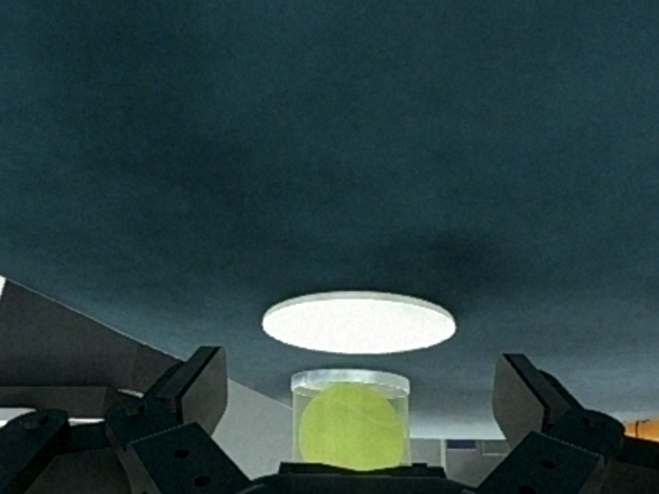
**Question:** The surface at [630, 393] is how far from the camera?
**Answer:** 300 mm

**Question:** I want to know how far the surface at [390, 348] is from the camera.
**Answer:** 200 mm

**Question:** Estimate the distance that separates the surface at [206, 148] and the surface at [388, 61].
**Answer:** 37 mm

